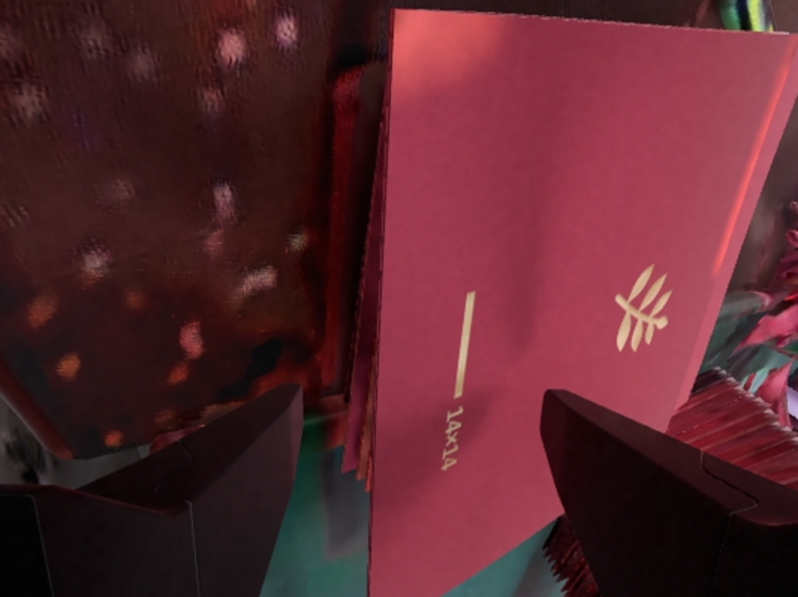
Q: What lateral and vertical jog brings the TCP onto the line toward point 288,587? Report lengths in mm. Tell me briefly.
A: To point right at point 288,587, I need to shift 47 mm left and 118 mm down.
Q: How should I move, left or right, to get my gripper in line with point 86,162? Tell me briefly.
A: Measured against the claw, point 86,162 lies left.
Q: Point 288,587: how far in front of the fingers, along the direction the hand points? Report lengths in mm. Tell me briefly.
A: The approach depth from the fingertips to point 288,587 is about 70 mm.
Q: Which direction, left or right, aligns the end effector with point 535,436? Tell me briefly.
A: To grasp point 535,436, the jaws have to slide right.
